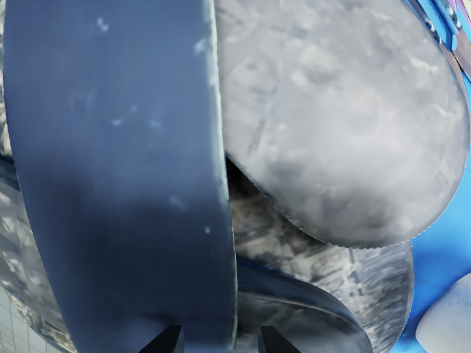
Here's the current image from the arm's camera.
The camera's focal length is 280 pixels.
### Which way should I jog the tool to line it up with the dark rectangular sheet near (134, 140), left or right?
left

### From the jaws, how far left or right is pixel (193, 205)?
0.7 centimetres to the left

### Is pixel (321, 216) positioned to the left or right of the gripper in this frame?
right

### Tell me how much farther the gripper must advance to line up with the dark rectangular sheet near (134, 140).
around 0.8 centimetres

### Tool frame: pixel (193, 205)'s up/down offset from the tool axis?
4.3 centimetres up

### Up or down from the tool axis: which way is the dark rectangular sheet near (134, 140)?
up

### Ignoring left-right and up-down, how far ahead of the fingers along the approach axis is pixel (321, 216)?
around 0.8 centimetres

